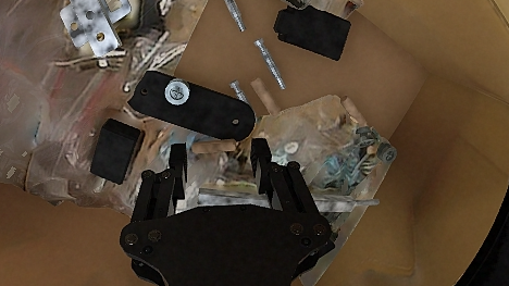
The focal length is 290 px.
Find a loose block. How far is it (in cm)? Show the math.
Position in the image: (112, 157)
Edges: (96, 145), (132, 157)
Size in pixels = √((132 - 96)² + (157 - 145)²) = 38 px
Physical size ≈ 2.4 cm
Distance = focal length · physical size / size in pixels = 290 · 2.4 / 38 = 18.3 cm
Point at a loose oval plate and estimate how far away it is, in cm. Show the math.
Position in the image: (200, 113)
Edges: (136, 87), (253, 127)
Size in pixels = √((253 - 136)² + (127 - 87)²) = 124 px
Physical size ≈ 8.2 cm
Distance = focal length · physical size / size in pixels = 290 · 8.2 / 124 = 19.2 cm
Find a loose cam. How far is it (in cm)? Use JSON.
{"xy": [177, 85], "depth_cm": 17.4}
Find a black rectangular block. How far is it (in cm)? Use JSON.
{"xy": [300, 34], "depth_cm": 17.2}
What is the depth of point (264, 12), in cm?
18.3
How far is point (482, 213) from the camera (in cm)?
11.1
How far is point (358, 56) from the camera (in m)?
0.195
